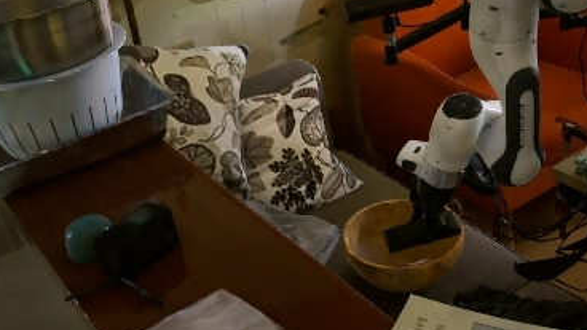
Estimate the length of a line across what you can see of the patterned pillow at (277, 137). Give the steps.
True size: about 34.2 cm
Opposite edges: (259, 95), (308, 210)
Size in the image = sqrt((308 - 259)^2 + (210 - 95)^2) = 125 px
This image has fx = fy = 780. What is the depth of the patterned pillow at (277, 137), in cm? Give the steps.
Distance = focal length * true size / size in the image = 780 * 34.2 / 125 = 213.4 cm
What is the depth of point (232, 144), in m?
2.02
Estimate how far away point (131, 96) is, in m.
1.30
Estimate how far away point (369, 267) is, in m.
1.70
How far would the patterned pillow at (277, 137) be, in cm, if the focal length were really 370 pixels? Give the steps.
Distance = focal length * true size / size in the image = 370 * 34.2 / 125 = 101.2 cm
